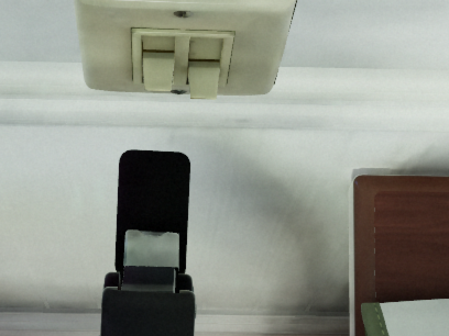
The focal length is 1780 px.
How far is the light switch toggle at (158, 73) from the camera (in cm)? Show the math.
True size ≈ 1.4 cm
Opposite edges: (158, 49), (158, 91)
Size in pixels = 91 − 49 = 42 px
Depth = focal length × true size / size in pixels = 1780 × 1.4 / 42 = 59.3 cm
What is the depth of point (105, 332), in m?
0.51
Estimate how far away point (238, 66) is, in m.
0.62
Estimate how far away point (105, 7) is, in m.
0.55
